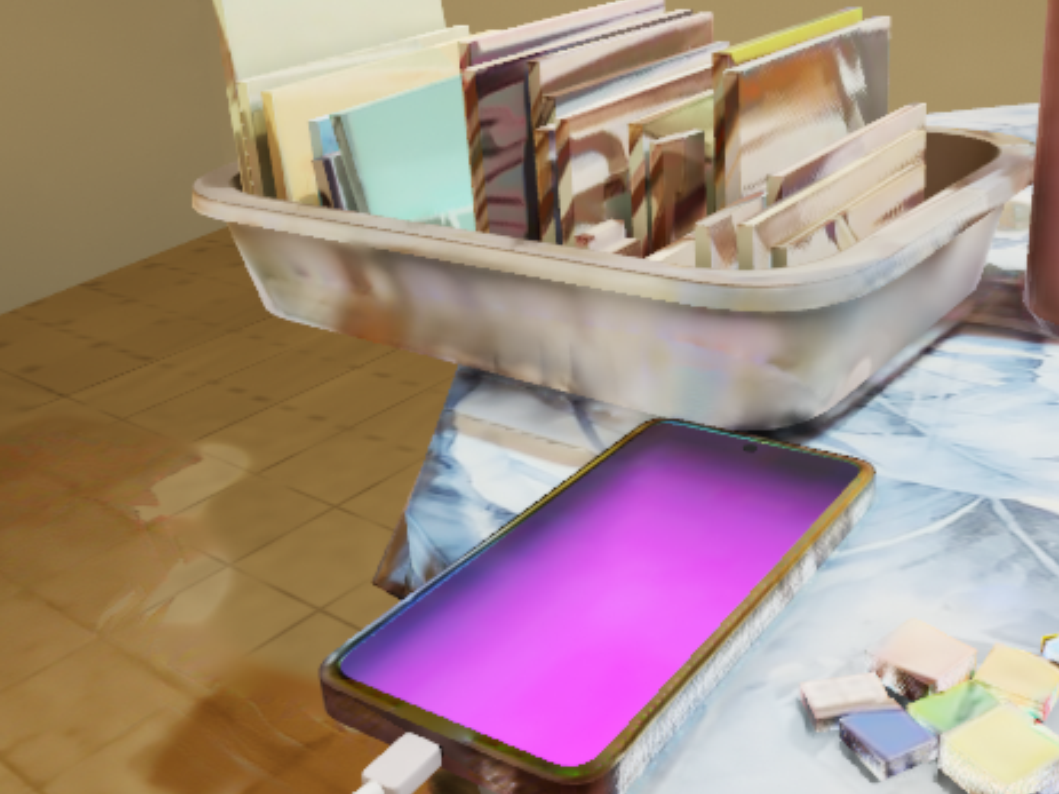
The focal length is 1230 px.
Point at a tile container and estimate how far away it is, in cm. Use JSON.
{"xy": [847, 312], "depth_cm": 41.2}
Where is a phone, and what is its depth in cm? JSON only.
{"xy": [604, 593], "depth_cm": 32.2}
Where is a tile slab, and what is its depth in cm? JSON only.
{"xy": [504, 186], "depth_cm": 46.6}
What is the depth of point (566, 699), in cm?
28.3
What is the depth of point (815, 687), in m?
0.291
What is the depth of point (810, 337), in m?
0.405
